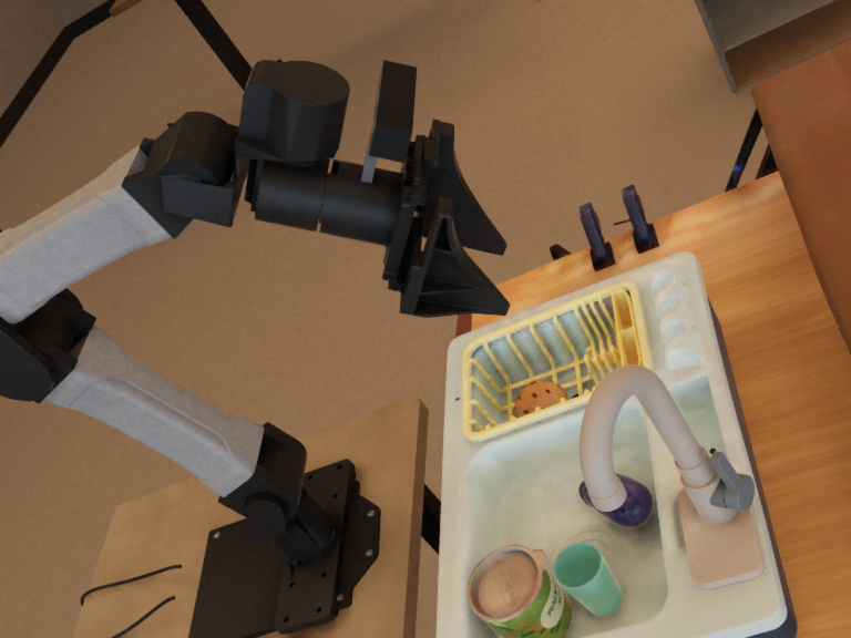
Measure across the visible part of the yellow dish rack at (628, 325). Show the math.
Actual span: about 18.3 cm
Edge pixels: (462, 396), (645, 326)
Span in the image = sqrt((645 - 462)^2 + (396 - 326)^2) = 196 px
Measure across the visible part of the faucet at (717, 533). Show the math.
Actual span: about 5.0 cm
Edge pixels: (684, 541), (755, 524)
Span in the image = sqrt((755 - 684)^2 + (541 - 524)^2) = 73 px
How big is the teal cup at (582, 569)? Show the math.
Actual span: about 6.2 cm
Edge pixels: (562, 550), (619, 606)
Span in the image = sqrt((619 - 562)^2 + (606 - 550)^2) = 80 px
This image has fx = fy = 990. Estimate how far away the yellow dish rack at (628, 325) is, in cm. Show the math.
Distance = focal length * actual span / span in the image = 990 * 18.3 / 196 = 92.4 cm
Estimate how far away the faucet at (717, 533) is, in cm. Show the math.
Distance = focal length * actual span / span in the image = 990 * 5.0 / 73 = 67.8 cm
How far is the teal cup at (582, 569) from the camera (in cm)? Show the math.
Distance = focal length * actual span / span in the image = 990 * 6.2 / 80 = 76.7 cm
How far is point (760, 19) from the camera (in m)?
2.456
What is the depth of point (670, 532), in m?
0.724
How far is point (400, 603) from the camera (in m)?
0.950
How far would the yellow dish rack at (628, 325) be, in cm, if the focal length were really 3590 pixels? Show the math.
Distance = focal length * actual span / span in the image = 3590 * 18.3 / 196 = 335.2 cm
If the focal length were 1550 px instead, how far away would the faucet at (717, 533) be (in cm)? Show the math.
Distance = focal length * actual span / span in the image = 1550 * 5.0 / 73 = 106.2 cm
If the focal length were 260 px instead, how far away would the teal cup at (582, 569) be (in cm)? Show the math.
Distance = focal length * actual span / span in the image = 260 * 6.2 / 80 = 20.1 cm
